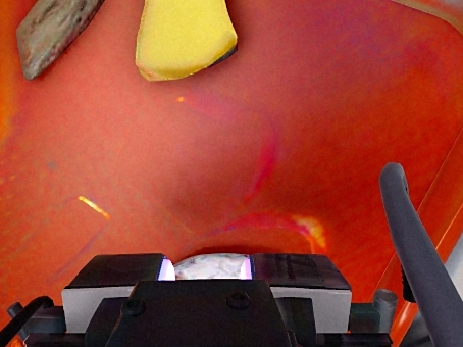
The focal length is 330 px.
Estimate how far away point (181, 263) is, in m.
0.188
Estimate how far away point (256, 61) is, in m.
0.165
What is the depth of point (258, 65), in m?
0.166
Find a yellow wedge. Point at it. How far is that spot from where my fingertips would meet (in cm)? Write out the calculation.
Where the fingertips would meet: at (208, 269), depth ≈ 13.5 cm
Yellow wedge: at (197, 33), depth ≈ 14.0 cm
Ahead = object depth - fingertip depth = 14.0 - 13.5 = 0.5 cm
Right of the fingertips ≈ -0.5 cm
Down from the fingertips ≈ -9.9 cm
Distance = √(ahead² + right² + down²) = √(0.5² + (-0.5)² + (-9.9)²) = 9.9 cm
